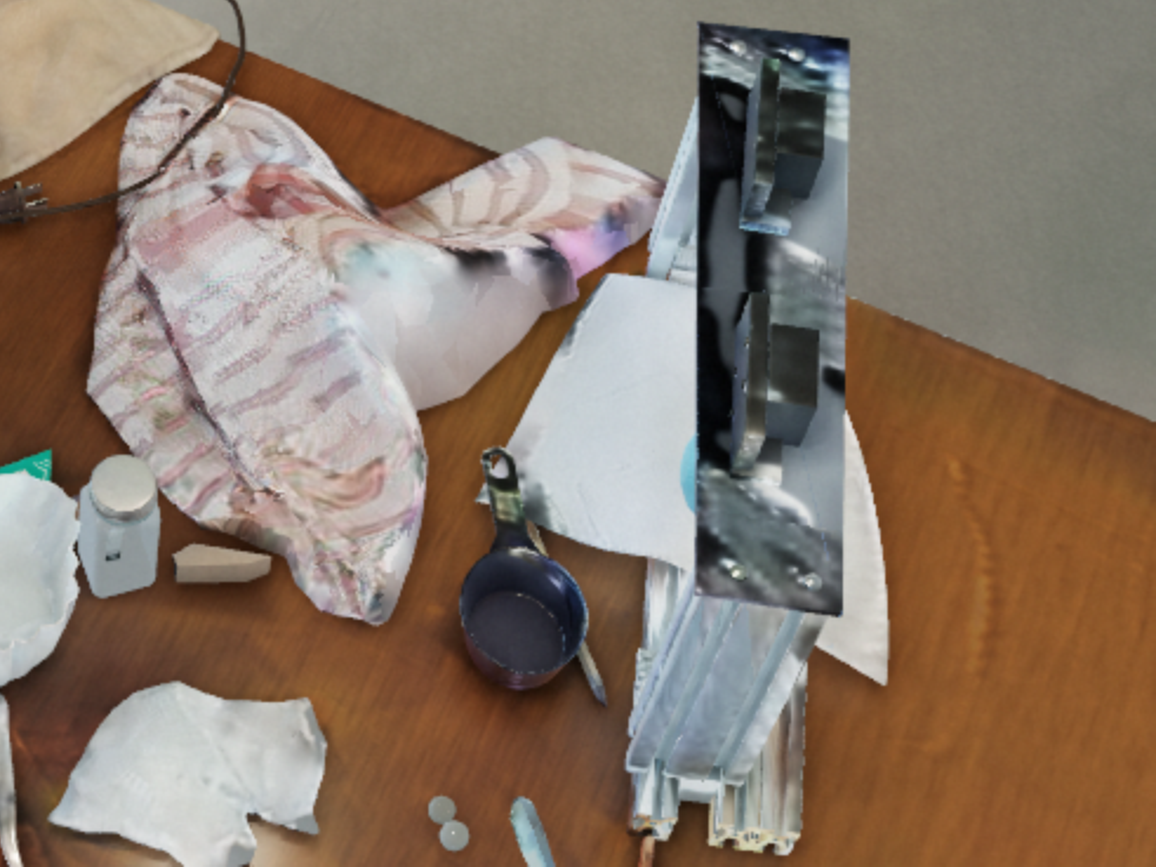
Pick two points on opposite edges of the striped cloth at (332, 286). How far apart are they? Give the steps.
Actual span: about 32.0 cm
Opposite edges: (120, 143), (475, 383)
Span in the image = sqrt((475 - 120)^2 + (383 - 143)^2) = 429 px
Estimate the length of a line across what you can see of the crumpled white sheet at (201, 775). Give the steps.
Actual span: about 15.1 cm
Opposite edges: (79, 760), (317, 791)
Span in the image = sqrt((317 - 79)^2 + (791 - 760)^2) = 240 px
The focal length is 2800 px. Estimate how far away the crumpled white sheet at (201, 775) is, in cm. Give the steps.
Depth = focal length * actual span / span in the image = 2800 * 15.1 / 240 = 176.2 cm
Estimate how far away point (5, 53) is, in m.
2.06
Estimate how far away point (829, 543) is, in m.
1.61
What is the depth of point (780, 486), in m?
1.63
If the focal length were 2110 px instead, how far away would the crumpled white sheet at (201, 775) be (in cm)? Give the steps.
Depth = focal length * actual span / span in the image = 2110 * 15.1 / 240 = 132.8 cm
